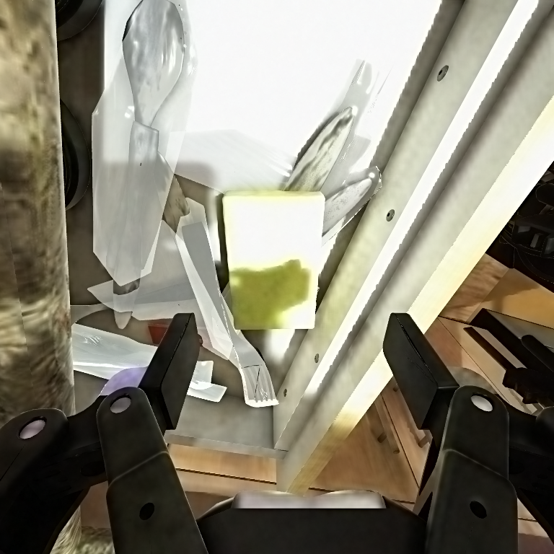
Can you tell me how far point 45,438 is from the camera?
2.49 inches

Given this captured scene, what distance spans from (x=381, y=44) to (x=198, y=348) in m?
0.20

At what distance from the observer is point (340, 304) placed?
0.21m

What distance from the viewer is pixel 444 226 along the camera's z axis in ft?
0.49

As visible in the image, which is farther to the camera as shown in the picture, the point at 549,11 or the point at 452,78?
the point at 452,78

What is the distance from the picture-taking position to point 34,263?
0.340ft

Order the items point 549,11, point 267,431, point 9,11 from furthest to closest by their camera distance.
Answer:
point 267,431
point 549,11
point 9,11

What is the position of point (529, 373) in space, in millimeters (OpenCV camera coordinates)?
(380, 145, 411)

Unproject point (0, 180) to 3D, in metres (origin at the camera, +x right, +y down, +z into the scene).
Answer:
(-0.085, -0.030, 0.084)

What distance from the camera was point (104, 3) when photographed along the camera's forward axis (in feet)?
0.50

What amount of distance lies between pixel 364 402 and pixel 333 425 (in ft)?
0.11

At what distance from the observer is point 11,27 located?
71 mm

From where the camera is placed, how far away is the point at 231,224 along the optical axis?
0.19 m

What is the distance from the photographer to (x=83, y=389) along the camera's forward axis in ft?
0.90

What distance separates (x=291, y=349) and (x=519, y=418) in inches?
8.67

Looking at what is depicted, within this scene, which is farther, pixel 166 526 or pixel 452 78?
pixel 452 78

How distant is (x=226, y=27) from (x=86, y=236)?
0.18m
